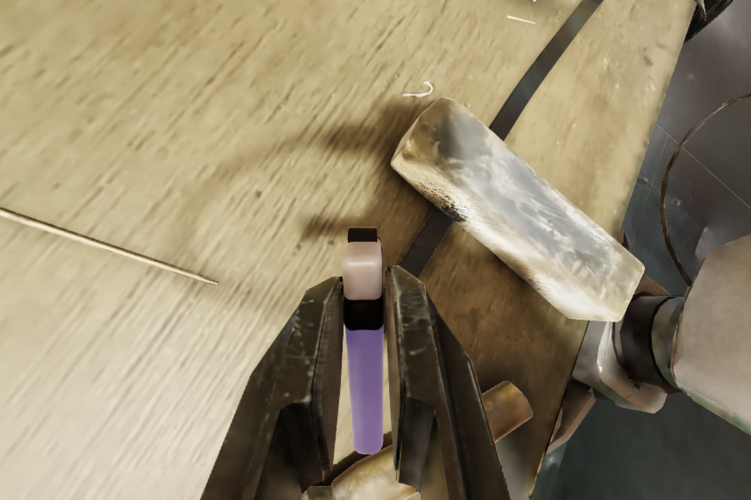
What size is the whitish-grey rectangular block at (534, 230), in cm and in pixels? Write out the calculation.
Physical size ≈ 18.5 cm
Endpoints: (413, 124), (625, 311)
Size in pixels = √((625 − 413)² + (311 − 124)²) = 283 px
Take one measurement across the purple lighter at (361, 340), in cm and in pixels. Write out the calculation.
Physical size ≈ 1.1 cm
Endpoints: (346, 340), (383, 340)
Size in pixels = 383 − 346 = 37 px
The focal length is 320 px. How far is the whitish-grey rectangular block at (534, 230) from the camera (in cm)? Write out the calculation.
Depth = focal length × physical size / size in pixels = 320 × 18.5 / 283 = 20.9 cm
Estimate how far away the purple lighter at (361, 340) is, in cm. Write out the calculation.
Depth = focal length × physical size / size in pixels = 320 × 1.1 / 37 = 9.5 cm
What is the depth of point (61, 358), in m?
0.157
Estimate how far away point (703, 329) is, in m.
0.234
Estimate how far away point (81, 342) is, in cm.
16.0
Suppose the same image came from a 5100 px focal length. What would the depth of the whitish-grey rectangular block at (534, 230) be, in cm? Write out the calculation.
Depth = focal length × physical size / size in pixels = 5100 × 18.5 / 283 = 333.4 cm
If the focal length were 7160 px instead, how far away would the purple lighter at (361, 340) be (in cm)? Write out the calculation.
Depth = focal length × physical size / size in pixels = 7160 × 1.1 / 37 = 212.9 cm
